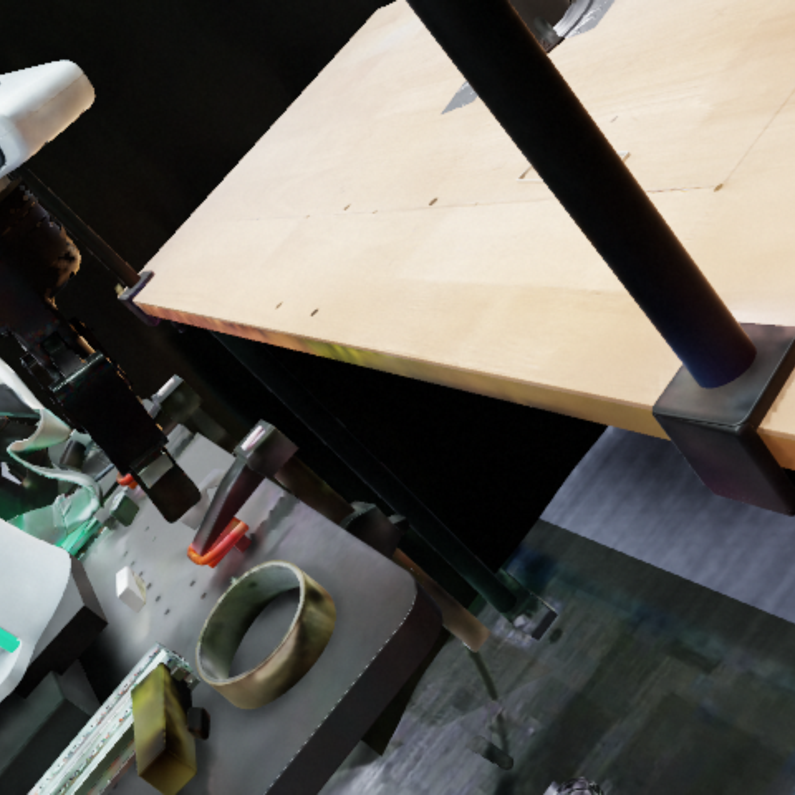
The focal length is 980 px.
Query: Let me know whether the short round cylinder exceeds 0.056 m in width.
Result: yes
